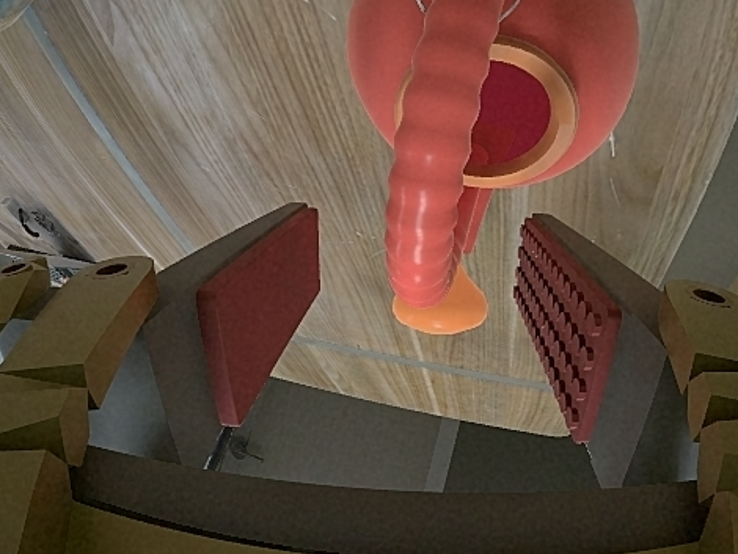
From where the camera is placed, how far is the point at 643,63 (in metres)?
0.168

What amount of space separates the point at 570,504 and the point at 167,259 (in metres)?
0.582

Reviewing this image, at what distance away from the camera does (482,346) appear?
461 millimetres

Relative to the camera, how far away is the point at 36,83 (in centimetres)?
31.8

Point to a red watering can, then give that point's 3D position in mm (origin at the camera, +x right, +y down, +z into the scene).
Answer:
[479,60], at (21, -44, 81)

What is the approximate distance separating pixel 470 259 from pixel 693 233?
1340mm

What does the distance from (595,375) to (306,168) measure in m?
0.290

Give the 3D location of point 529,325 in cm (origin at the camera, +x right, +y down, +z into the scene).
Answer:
(3.2, 1.0, 8.7)

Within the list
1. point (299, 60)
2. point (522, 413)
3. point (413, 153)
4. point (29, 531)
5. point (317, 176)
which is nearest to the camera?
point (29, 531)

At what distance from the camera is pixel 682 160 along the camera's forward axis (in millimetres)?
200

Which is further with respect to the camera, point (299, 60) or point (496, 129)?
point (299, 60)

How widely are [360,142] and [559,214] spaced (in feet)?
0.447

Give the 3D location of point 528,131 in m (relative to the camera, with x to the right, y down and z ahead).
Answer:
(0.081, -0.078, 0.218)

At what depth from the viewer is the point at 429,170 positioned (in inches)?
3.39

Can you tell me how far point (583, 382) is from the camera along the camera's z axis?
0.055 metres

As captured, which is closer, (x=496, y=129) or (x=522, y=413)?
(x=496, y=129)

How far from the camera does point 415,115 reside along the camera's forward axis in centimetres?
8.5

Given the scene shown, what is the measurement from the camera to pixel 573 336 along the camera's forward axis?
0.194 ft
